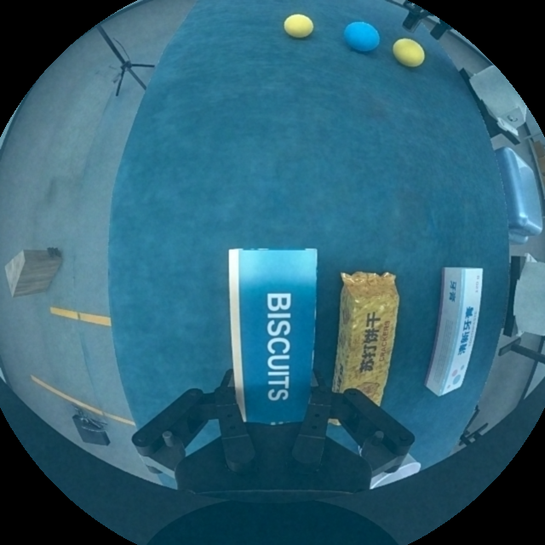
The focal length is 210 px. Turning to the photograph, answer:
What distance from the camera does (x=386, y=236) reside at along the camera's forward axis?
0.719 ft

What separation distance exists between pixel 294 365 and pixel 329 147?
0.23 m

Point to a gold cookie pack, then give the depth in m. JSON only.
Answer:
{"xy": [367, 360], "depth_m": 0.190}

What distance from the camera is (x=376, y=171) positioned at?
0.21 metres

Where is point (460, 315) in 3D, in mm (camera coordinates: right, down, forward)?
(240, 55, 188)

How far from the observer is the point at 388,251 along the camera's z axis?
0.723 ft

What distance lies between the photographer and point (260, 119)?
0.680ft

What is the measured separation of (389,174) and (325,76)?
0.18 m

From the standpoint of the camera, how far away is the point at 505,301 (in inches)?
9.18

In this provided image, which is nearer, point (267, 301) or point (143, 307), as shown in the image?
point (267, 301)

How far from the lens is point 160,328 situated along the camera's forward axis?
220 millimetres

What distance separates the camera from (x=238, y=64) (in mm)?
199

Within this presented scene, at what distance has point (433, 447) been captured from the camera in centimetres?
25.1

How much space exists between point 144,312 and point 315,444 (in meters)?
0.23

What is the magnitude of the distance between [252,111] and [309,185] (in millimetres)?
124

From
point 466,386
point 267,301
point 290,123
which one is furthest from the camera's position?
point 466,386

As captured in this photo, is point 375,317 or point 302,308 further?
point 375,317

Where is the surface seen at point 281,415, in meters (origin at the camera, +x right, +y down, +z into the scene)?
(0.006, 0.100, 0.122)
